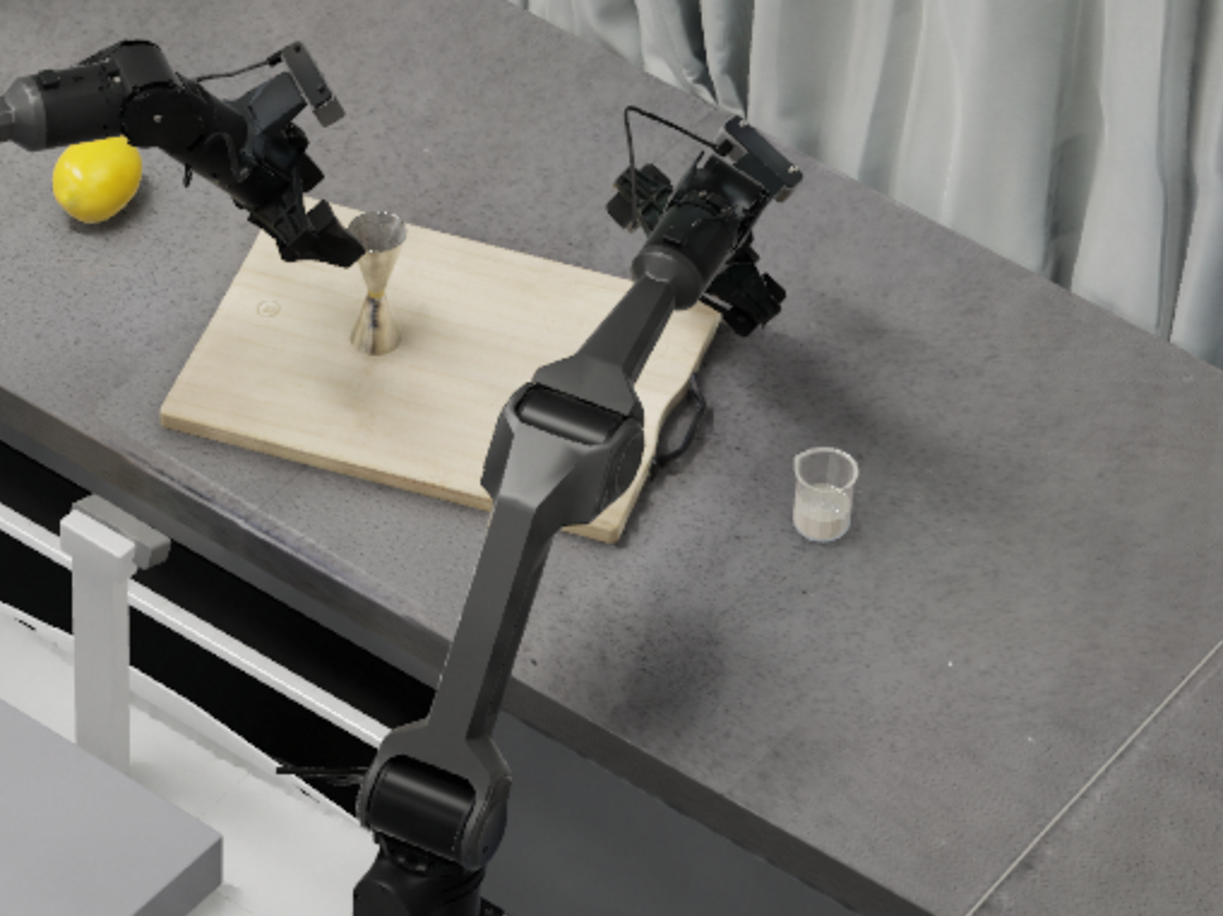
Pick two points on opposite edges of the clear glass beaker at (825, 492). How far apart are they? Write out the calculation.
Physical size ≈ 7.2 cm
Endpoints: (823, 540), (827, 447)
Apparent size = sqrt((827 - 823)^2 + (540 - 447)^2) = 93 px
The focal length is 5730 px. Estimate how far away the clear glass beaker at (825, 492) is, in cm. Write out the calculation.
Distance = focal length * physical size / apparent size = 5730 * 7.2 / 93 = 443.6 cm
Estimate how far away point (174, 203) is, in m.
4.664
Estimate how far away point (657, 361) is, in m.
4.519
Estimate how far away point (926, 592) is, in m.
4.375
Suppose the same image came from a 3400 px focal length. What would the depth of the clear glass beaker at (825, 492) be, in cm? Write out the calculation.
Distance = focal length * physical size / apparent size = 3400 * 7.2 / 93 = 263.2 cm
